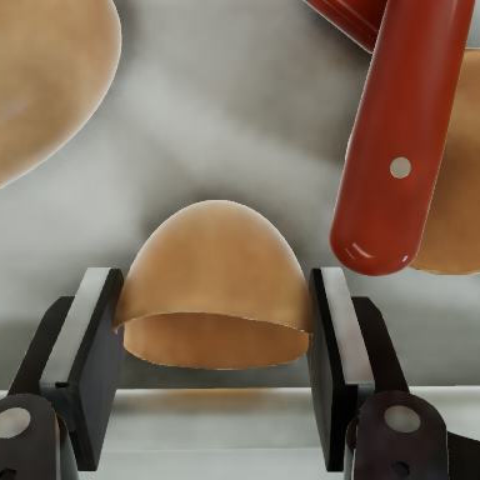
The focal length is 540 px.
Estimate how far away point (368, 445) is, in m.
0.074
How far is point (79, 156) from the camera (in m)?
0.131
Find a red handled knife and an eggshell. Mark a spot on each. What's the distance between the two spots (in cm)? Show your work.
Red handled knife: at (399, 70), depth ~ 9.3 cm
Eggshell: at (203, 266), depth ~ 10.0 cm
Offset across the image ~ 4.9 cm
Depth offset = 10.0 - 9.3 = 0.7 cm
Distance = sqrt(offset across the image**2 + depth offset**2) = sqrt(4.9**2 + 0.7**2) = 4.9 cm
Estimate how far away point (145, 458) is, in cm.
15.6
